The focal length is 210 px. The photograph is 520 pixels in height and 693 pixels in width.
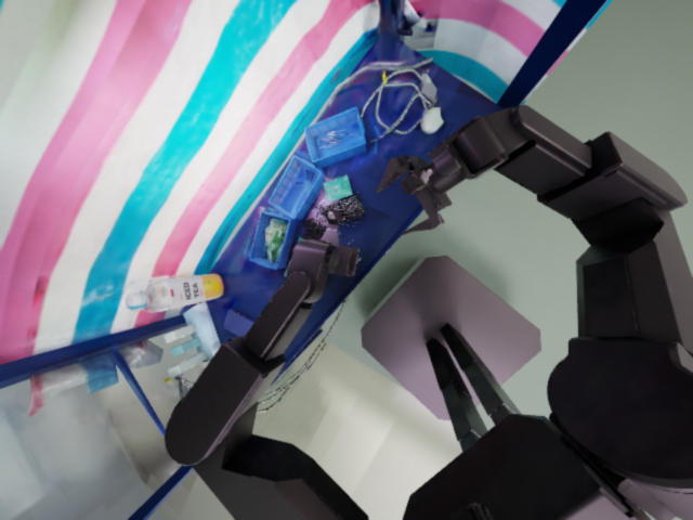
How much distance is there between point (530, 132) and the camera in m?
0.308

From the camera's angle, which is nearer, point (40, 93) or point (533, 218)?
point (40, 93)

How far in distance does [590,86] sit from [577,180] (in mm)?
1280

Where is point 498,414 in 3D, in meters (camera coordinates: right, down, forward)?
(0.328, 0.332, 0.463)

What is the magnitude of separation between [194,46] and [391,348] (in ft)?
3.808

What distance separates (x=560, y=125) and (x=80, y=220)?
182.6cm

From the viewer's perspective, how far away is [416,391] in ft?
3.392

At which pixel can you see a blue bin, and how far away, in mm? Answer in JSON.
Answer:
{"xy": [352, 150], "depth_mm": 534}

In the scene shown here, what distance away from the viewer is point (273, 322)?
0.348 m

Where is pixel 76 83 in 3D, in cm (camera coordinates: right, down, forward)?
(-39.4, -25.6, 31.3)

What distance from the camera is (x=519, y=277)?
1.135 m

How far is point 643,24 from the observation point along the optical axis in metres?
0.982

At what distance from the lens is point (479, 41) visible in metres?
0.563

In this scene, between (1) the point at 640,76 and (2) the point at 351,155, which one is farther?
(1) the point at 640,76

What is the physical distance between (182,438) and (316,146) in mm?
648

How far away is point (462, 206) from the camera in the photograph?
3.879ft

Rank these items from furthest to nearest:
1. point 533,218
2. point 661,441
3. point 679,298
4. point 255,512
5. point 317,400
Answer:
point 317,400
point 533,218
point 255,512
point 679,298
point 661,441

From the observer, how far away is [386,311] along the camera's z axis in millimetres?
1052
